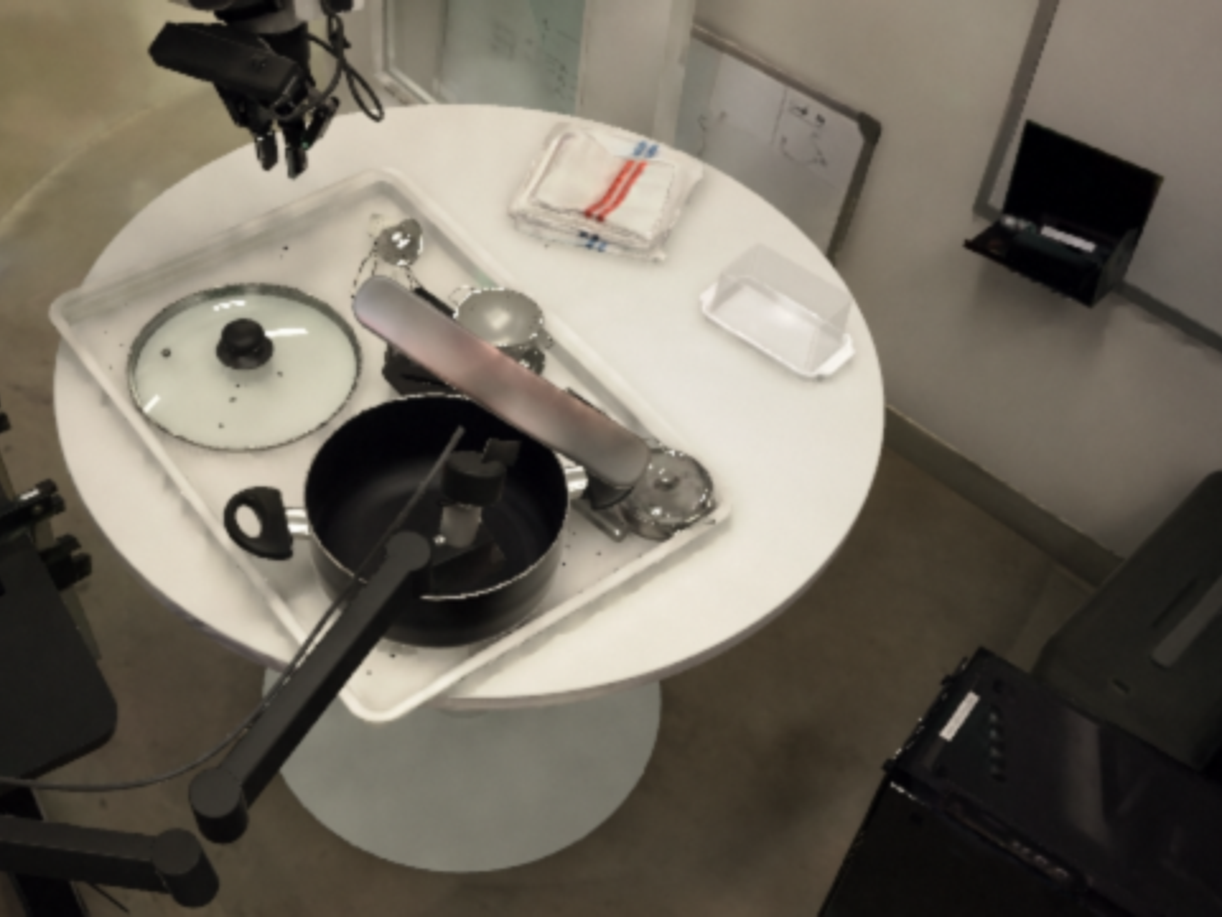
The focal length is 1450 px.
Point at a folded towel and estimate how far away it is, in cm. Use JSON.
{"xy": [591, 189], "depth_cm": 175.4}
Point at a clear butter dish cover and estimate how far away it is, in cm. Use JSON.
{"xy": [813, 332], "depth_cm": 157.3}
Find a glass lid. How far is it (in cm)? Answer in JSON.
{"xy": [227, 393], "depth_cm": 150.1}
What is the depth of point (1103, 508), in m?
2.274
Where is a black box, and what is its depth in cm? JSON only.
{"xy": [1060, 271], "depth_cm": 196.8}
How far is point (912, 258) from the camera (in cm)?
228.8
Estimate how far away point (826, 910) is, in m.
1.811
